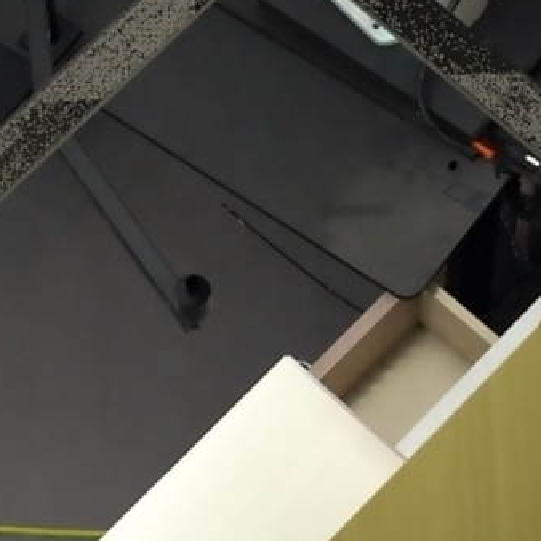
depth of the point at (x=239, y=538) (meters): 2.33
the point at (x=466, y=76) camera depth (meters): 1.36
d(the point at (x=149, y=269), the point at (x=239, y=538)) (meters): 0.57
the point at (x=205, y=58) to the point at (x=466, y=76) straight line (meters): 2.15
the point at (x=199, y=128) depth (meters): 3.46
